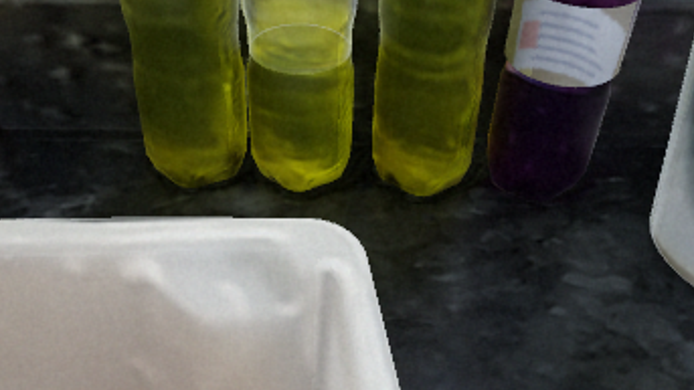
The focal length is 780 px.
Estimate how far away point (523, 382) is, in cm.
36.7
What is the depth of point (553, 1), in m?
0.378
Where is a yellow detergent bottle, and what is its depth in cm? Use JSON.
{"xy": [207, 132], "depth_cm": 43.3}
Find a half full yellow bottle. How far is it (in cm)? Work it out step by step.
Pixel: (296, 102)
Edges: (241, 4), (355, 4)
Span in pixels = 355 - 241 = 114 px
Real span ≈ 5.8 cm
Distance = focal length × real span / span in pixels = 780 × 5.8 / 114 = 39.7 cm
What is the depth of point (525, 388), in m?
0.365
